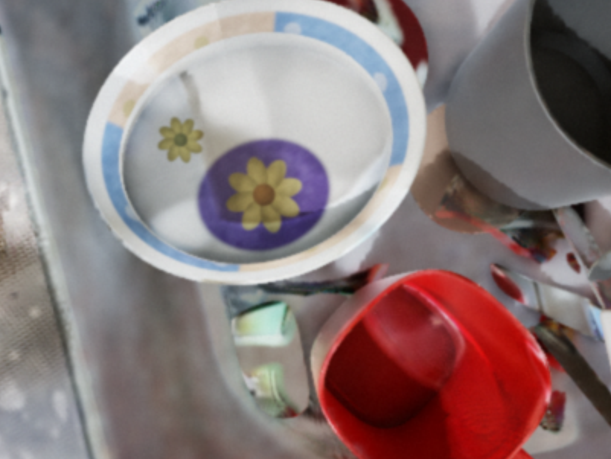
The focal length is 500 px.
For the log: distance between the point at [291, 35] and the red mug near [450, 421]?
Approx. 20.7 cm.
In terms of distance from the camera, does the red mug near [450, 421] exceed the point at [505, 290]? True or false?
False.
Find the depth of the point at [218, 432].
Approx. 27.8 cm.
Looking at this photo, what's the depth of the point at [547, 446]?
Approx. 28.1 cm.
